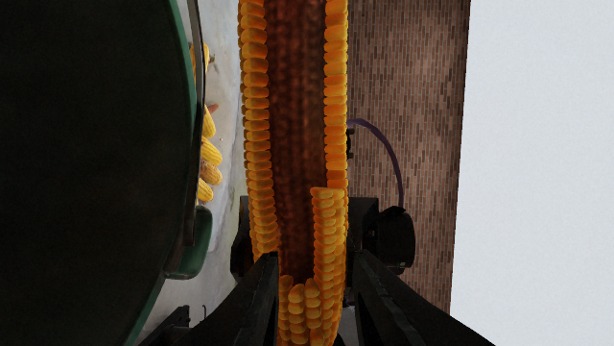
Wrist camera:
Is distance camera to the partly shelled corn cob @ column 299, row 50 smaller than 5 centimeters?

no

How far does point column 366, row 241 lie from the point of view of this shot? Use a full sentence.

The camera is separated from point column 366, row 241 by 17.5 centimeters.

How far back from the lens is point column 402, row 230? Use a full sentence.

By my estimate, point column 402, row 230 is 26.6 centimeters from the camera.

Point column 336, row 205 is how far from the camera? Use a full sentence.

The camera sees point column 336, row 205 at a depth of 11.6 centimeters.

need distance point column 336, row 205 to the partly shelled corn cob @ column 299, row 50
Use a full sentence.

A string stretched from point column 336, row 205 to the partly shelled corn cob @ column 299, row 50 would measure 6.5 centimeters.

